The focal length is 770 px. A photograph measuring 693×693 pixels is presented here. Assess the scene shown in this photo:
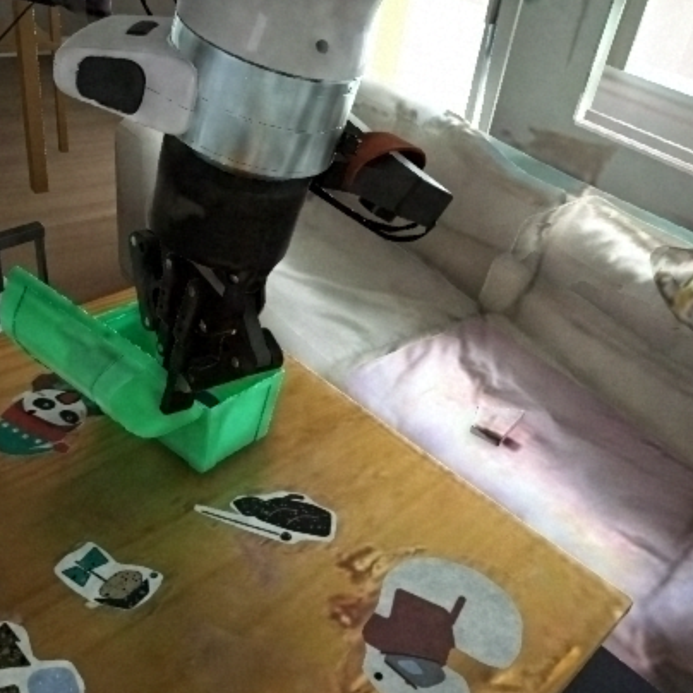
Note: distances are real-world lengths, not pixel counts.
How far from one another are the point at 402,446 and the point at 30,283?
0.297m

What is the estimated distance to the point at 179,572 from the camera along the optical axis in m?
0.477

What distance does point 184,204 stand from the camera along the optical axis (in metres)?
0.358

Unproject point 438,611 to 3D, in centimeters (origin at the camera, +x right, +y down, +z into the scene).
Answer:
(5.7, 16.6, 48.3)

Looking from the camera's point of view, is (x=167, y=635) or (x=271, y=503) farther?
(x=271, y=503)

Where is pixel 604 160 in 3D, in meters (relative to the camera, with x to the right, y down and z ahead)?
(0.693, -0.500, 2.116)

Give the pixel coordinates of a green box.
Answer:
(107, 359)

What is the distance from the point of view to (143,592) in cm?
46.1

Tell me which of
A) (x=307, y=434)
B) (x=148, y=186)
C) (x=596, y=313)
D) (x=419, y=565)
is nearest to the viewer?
(x=419, y=565)

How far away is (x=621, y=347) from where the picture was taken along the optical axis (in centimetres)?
152.5

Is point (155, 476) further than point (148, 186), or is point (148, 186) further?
point (148, 186)

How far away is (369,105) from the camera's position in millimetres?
2134

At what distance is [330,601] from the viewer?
0.477 m

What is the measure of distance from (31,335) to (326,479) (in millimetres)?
228

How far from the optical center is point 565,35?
2111mm

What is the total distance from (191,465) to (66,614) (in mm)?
135

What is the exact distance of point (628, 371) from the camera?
59.67 inches

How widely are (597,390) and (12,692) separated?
1371 millimetres
